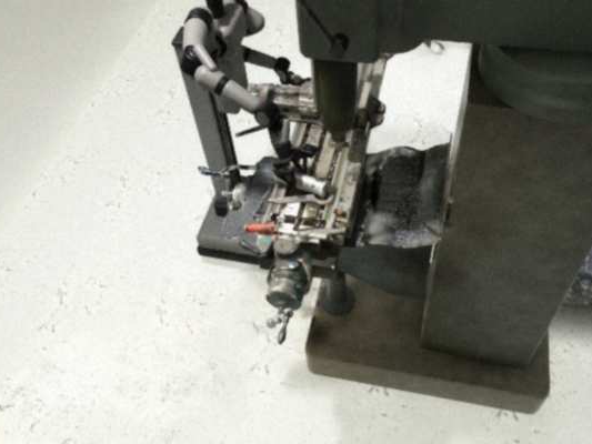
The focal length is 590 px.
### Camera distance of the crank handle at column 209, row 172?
2.2 meters

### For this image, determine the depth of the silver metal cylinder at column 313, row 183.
1.9 meters

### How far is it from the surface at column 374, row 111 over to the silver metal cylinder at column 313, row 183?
0.4 meters

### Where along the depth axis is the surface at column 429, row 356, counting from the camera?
2.5 meters

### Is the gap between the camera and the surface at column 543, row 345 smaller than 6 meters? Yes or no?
yes

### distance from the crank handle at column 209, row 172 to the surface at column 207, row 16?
0.5 meters

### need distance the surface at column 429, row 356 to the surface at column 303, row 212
1.0 meters

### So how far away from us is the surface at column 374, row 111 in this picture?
2.1 meters

